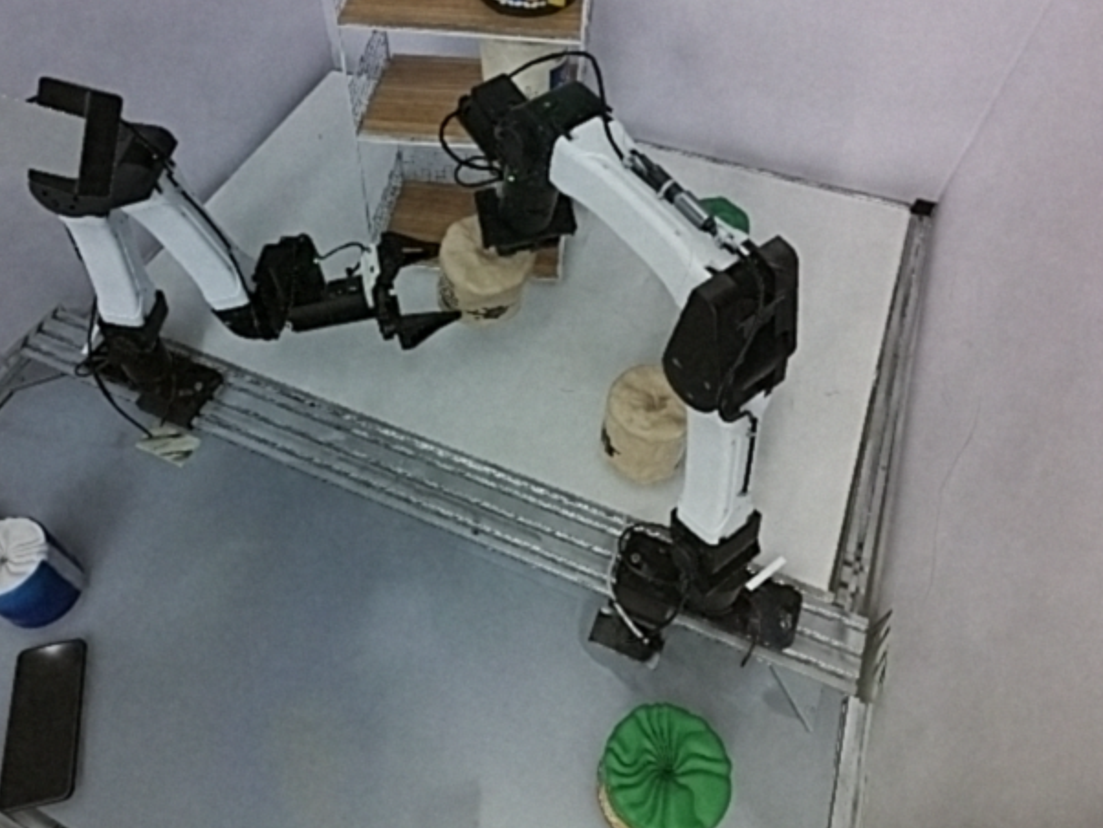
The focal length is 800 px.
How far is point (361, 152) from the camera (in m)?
1.468
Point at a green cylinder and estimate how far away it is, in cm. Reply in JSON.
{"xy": [675, 768], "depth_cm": 74.0}
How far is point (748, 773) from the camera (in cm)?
83.2
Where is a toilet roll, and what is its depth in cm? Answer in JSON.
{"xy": [30, 565], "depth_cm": 89.5}
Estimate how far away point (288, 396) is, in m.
1.179
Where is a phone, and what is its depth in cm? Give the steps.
Position in the image: (59, 708)
Edge pixels: (7, 721), (80, 730)
Size in pixels = sqrt((80 - 7)**2 + (730 - 721)**2) = 74 px
Real size ~ 8.4 cm
Distance from the camera = focal length * real size / size in pixels = 800 * 8.4 / 74 = 90.8 cm
